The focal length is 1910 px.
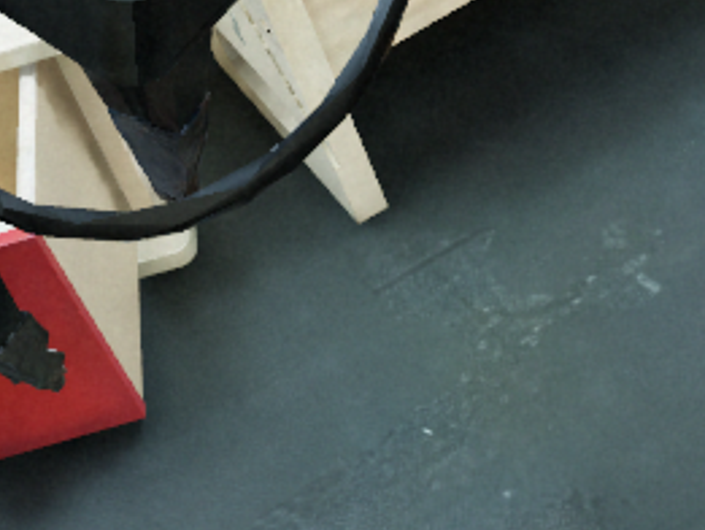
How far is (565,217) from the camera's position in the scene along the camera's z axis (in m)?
0.637

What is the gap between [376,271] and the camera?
645 millimetres

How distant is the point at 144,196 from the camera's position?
2.173 feet

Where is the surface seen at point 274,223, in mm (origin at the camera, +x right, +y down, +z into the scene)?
(-28, -15, 677)

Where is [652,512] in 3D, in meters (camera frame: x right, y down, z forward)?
(0.085, 0.070, 0.544)

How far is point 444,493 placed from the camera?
0.570m

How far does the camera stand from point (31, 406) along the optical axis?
0.607 m

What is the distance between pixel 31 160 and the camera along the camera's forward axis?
1.898 ft

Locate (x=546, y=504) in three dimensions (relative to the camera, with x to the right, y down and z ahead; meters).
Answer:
(0.056, 0.070, 0.556)

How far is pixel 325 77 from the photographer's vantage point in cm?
62.1

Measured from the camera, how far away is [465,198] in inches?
25.88

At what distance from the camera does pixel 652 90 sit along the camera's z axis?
2.194 ft

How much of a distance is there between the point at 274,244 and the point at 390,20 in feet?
1.136
